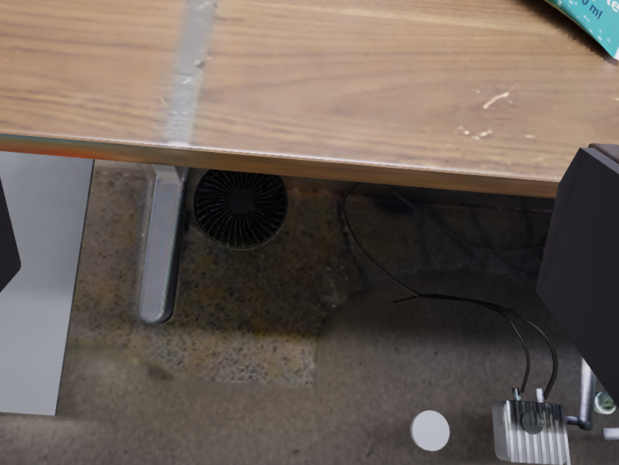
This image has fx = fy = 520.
Camera-wise, the surface at (168, 107) or the black fan seen at (239, 195), which is closer? Looking at the surface at (168, 107) and the black fan seen at (239, 195), the camera sits closer to the surface at (168, 107).
Depth-wise, the surface at (439, 373) or the surface at (605, 166): which comes first? Checking the surface at (439, 373) against the surface at (605, 166), the one with less depth is the surface at (605, 166).
From the camera, how far is the surface at (374, 212)? The surface at (374, 212) has a depth from the camera of 124.3 cm.
